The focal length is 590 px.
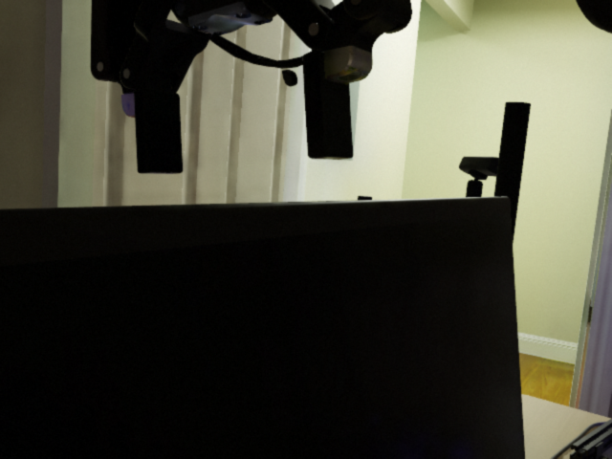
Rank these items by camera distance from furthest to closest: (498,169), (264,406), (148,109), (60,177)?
(60,177), (498,169), (148,109), (264,406)

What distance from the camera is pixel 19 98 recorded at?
987mm

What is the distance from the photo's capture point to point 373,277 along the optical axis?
0.620ft

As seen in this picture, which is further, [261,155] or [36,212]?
[261,155]

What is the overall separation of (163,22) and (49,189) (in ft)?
2.495

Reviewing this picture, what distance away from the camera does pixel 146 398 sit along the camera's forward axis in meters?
0.114

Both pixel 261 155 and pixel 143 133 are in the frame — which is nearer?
pixel 143 133

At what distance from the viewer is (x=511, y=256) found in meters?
0.313

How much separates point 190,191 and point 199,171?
46mm

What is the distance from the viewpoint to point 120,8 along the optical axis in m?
0.288

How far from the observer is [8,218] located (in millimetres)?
94

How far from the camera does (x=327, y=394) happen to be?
0.165 metres

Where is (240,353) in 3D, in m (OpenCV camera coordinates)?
(-0.015, 0.028, 0.136)

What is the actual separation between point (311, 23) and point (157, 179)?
957 millimetres

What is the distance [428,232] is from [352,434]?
85 millimetres

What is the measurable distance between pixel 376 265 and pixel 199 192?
108.2cm

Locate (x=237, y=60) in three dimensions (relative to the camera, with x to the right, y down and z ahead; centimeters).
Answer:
(-15.2, -37.5, 131.5)

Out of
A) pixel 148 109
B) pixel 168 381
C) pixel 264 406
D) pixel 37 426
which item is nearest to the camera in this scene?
pixel 37 426

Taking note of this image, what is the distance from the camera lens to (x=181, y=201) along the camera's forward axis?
1193 mm

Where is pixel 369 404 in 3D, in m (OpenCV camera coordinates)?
(0.020, 0.054, 0.184)

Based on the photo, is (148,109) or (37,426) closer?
(37,426)

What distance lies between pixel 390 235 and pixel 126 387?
11.3cm

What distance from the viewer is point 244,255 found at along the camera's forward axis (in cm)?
13.9
